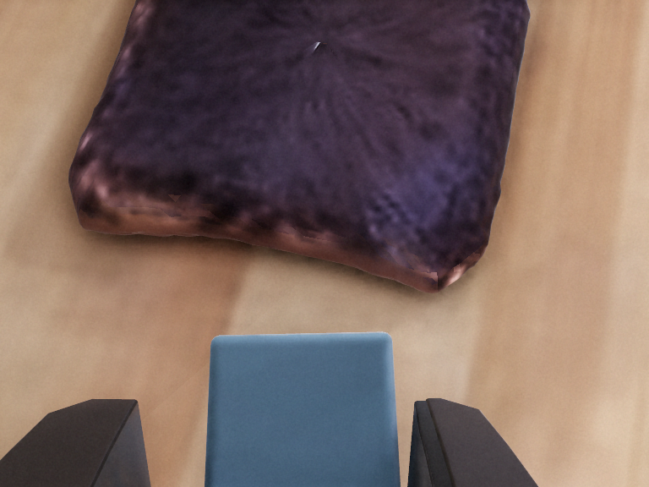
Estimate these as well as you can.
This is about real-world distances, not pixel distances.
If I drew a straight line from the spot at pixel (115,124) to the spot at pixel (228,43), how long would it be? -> 0.035 meters
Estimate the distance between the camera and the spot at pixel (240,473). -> 0.103 meters
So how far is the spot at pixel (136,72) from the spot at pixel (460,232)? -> 0.091 meters
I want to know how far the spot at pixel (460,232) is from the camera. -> 0.161 meters
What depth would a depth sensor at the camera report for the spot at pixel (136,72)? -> 0.176 meters
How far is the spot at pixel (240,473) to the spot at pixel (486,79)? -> 0.117 meters
